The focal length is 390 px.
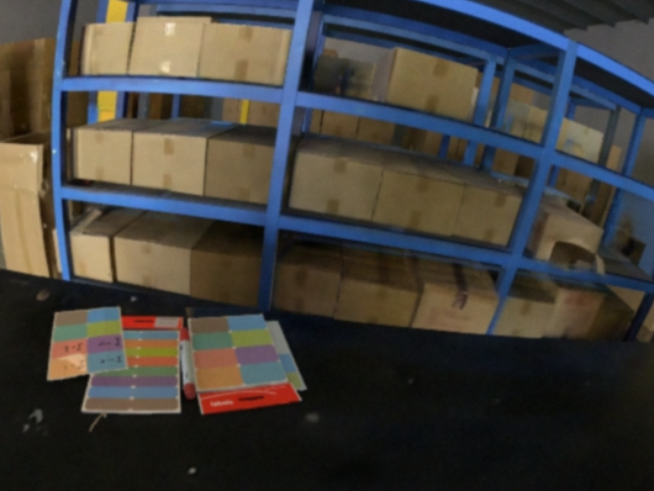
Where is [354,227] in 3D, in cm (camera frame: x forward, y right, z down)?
(146.2, 10.4, -6.7)

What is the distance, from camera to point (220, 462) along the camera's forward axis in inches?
15.36

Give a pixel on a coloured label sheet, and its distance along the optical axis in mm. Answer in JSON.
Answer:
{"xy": [85, 343], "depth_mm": 514}

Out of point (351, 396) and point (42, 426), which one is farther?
point (351, 396)

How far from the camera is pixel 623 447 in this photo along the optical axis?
0.45 m

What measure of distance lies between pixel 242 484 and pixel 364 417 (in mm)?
195

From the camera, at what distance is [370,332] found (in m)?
0.69

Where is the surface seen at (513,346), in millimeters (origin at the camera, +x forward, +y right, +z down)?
(714, 379, 201)

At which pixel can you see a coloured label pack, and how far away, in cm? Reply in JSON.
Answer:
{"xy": [230, 362], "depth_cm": 54.9}

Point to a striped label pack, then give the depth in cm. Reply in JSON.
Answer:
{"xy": [143, 343], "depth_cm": 54.8}

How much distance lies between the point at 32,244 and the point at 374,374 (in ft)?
6.26

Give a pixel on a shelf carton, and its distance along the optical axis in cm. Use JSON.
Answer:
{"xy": [158, 257], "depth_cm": 157.6}

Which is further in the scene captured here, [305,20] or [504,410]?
[305,20]

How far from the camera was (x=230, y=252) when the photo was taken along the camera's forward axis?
1580 millimetres

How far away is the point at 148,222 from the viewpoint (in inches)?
68.90

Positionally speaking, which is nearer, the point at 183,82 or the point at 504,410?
the point at 504,410

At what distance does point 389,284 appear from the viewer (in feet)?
5.26

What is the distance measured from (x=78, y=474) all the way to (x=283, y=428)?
0.26 metres

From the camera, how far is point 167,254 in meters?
1.57

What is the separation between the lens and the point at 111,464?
34.7 cm

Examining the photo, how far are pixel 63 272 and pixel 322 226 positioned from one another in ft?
4.07
